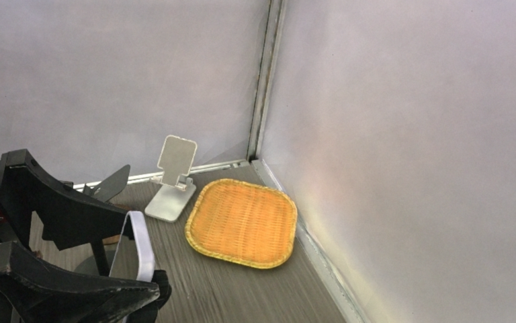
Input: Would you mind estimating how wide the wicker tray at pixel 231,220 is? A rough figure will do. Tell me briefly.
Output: Best guess: 8 inches.
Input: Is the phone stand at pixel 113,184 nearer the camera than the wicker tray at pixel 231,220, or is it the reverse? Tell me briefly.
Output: the phone stand
